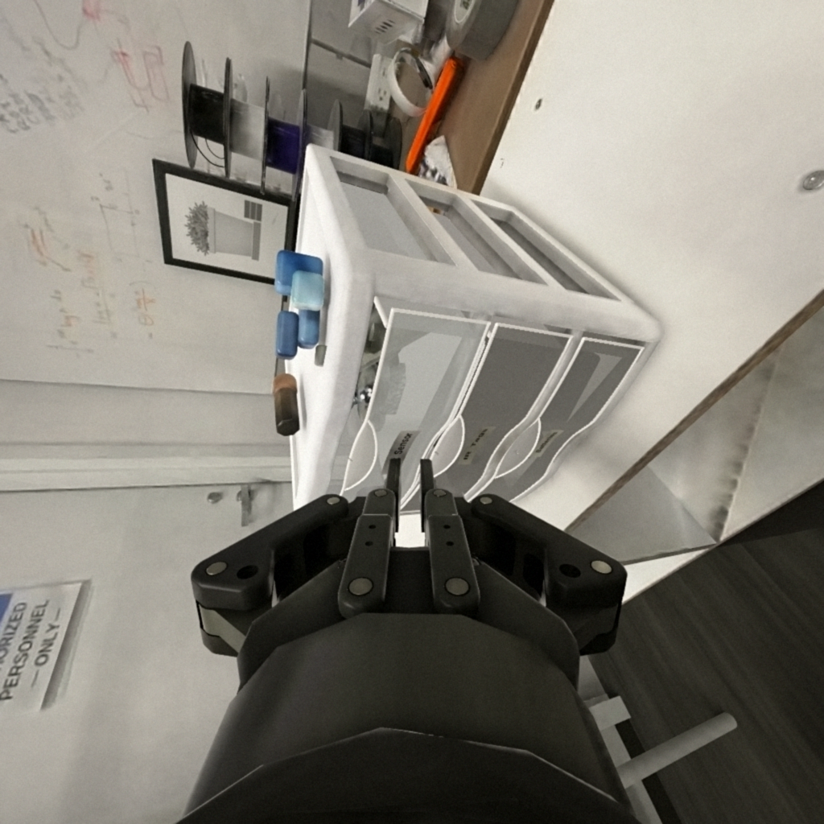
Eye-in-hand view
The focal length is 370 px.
Give the distance from the end effector fingertips to the point at [672, 104]. Report lengths in cm.
24.7cm.
Question for the scene: gripper goes 10cm ahead in its facing direction — is the point at [645, 89] still beyond it? Reply YES or NO.
NO.
How far is the point at [671, 14] from the end effector fingertips? Report lengths in cm.
29.1cm.
Where does the point at [645, 89] sit, left or right, with respect to the gripper?
Right.
